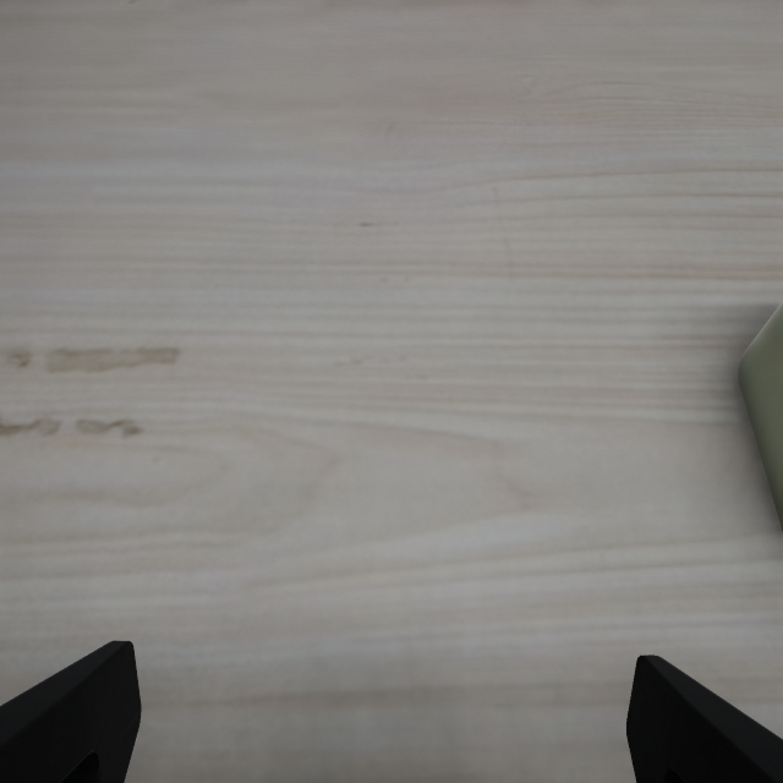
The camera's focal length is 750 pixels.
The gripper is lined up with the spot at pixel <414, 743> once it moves 0.5 centimeters to the right and 5.1 centimeters down.
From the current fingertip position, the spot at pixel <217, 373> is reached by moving 5.2 centimeters to the left, 0.5 centimeters up and 12.0 centimeters forward.
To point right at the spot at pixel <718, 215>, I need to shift 11.1 centimeters to the right and 4.3 centimeters up.
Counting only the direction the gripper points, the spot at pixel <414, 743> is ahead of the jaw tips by 3.9 centimeters.
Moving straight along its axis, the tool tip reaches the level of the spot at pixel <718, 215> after 17.8 centimeters.
